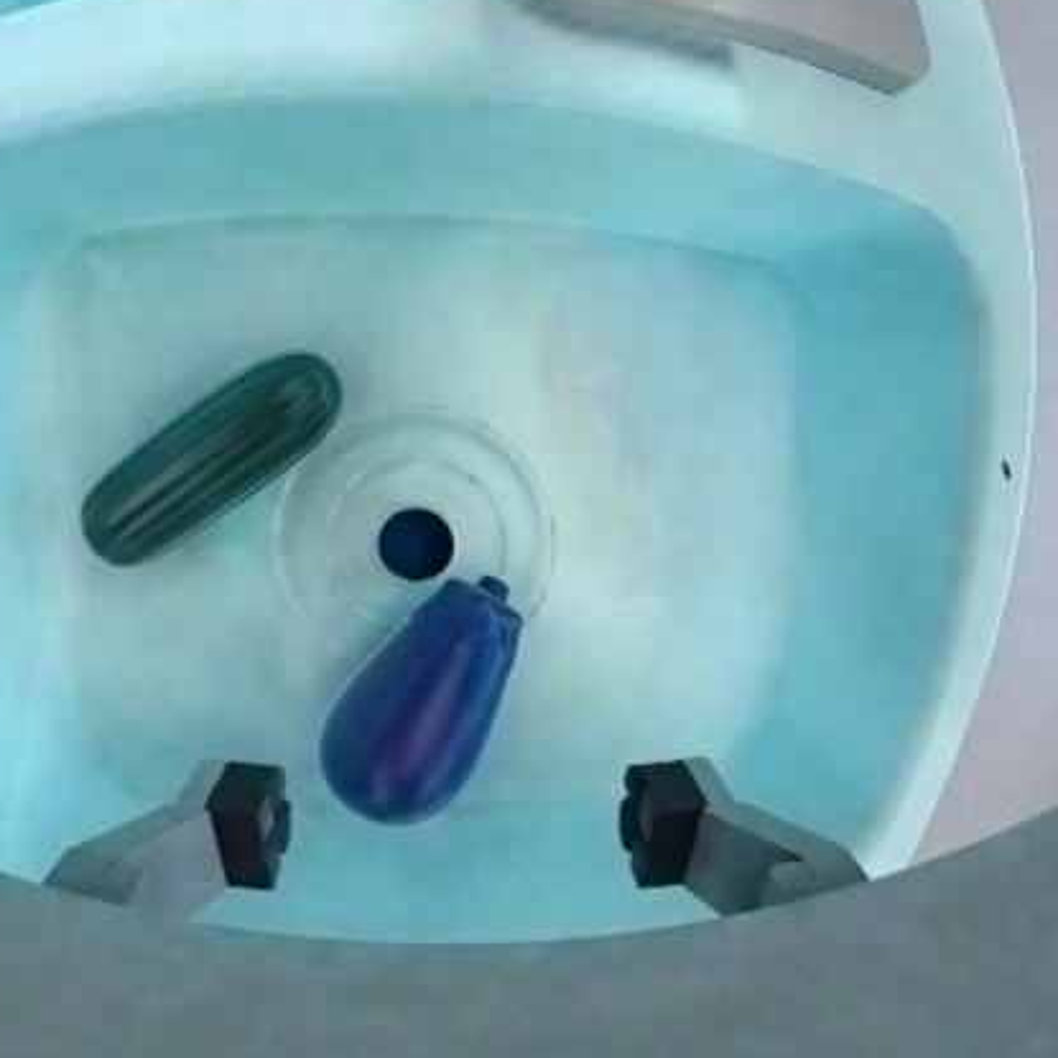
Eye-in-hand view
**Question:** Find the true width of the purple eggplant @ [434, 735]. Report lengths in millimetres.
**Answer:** Around 31 mm.

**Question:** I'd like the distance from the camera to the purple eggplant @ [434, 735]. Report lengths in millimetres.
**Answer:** Around 119 mm.

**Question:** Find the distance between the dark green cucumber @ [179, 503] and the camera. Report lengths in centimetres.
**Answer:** Around 11.6 cm.

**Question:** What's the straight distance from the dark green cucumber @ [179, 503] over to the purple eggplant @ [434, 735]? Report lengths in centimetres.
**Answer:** Around 6.8 cm.

